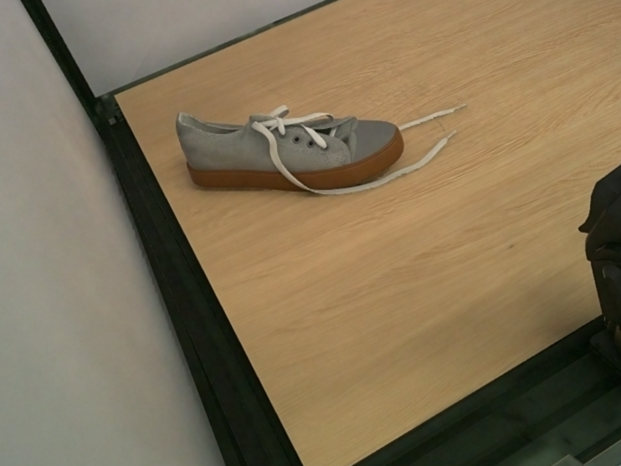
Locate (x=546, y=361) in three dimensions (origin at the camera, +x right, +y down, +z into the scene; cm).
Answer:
(17.7, 9.6, 42.2)

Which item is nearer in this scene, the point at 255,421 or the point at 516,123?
the point at 255,421

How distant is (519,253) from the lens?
50.4 cm

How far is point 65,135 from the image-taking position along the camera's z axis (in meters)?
0.552

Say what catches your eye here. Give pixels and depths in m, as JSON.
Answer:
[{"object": "grey shoe", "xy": [307, 146], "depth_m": 0.612}]

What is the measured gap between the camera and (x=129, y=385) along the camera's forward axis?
315 millimetres

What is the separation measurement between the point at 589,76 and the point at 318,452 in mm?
536

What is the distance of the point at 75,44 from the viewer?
85.2 centimetres

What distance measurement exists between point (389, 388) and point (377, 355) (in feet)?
0.105

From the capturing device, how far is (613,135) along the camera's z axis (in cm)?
58.6

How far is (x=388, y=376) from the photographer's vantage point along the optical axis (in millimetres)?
445

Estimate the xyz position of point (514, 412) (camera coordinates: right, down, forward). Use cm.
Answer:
(14.4, 12.7, 40.1)

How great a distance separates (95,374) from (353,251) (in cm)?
32.0

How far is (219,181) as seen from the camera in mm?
649

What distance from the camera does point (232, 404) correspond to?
47.9cm

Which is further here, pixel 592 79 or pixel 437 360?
pixel 592 79

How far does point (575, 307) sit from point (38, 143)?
42.8 centimetres
